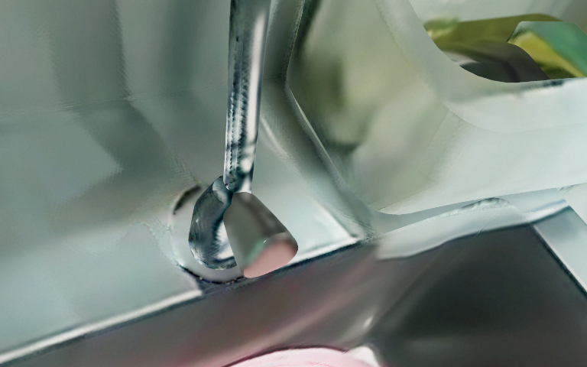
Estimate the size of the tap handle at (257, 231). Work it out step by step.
Physical size ≈ 4.3 cm
Endpoints: (241, 191), (274, 270)
Apparent size = sqrt((274 - 241)^2 + (270 - 191)^2) = 86 px
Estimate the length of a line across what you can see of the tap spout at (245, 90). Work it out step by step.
Physical size ≈ 1.5 cm
Endpoints: (227, 89), (262, 91)
Apparent size = sqrt((262 - 227)^2 + (91 - 89)^2) = 35 px
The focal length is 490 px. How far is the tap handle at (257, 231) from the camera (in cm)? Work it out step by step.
Depth = focal length * physical size / apparent size = 490 * 4.3 / 86 = 24.5 cm
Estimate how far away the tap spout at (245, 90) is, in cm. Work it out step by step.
Depth = focal length * physical size / apparent size = 490 * 1.5 / 35 = 21.0 cm
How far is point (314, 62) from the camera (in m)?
0.328
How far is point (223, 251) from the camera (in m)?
0.269
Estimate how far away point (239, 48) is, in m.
0.195
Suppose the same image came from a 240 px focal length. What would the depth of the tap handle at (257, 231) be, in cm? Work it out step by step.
Depth = focal length * physical size / apparent size = 240 * 4.3 / 86 = 12.0 cm
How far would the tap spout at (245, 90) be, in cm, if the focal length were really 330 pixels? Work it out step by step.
Depth = focal length * physical size / apparent size = 330 * 1.5 / 35 = 14.1 cm
